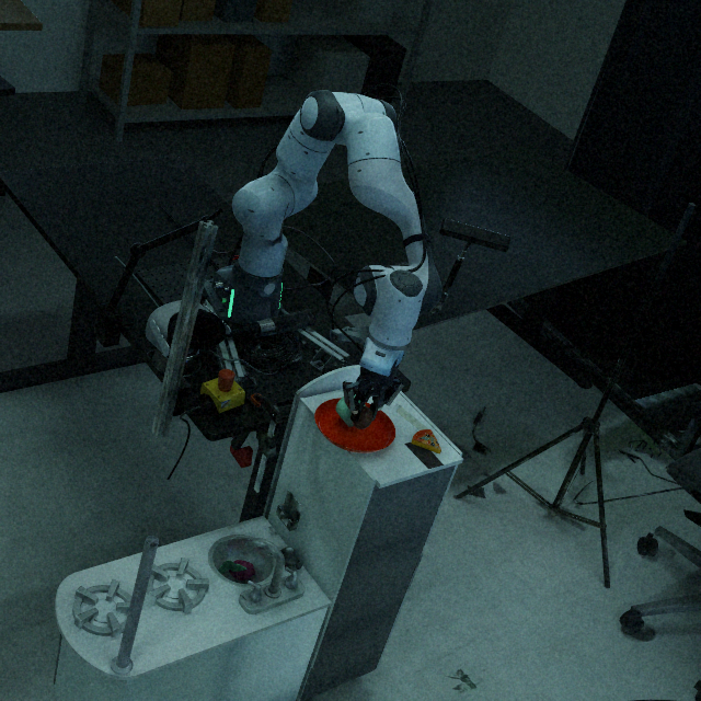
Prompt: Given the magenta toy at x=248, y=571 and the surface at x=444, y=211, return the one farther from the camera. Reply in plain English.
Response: I think the surface at x=444, y=211.

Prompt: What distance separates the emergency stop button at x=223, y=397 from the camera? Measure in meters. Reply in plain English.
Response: Estimated at 2.56 m.

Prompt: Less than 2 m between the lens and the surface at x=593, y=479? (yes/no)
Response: No.

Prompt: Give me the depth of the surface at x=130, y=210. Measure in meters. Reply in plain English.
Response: It's about 3.25 m away.

